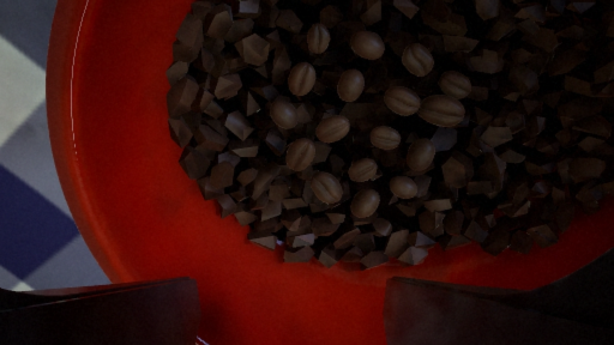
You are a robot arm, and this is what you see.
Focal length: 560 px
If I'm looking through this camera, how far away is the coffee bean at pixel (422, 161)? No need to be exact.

16 cm

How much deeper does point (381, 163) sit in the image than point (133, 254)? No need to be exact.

2 cm

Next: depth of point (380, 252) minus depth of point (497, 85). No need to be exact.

3 cm

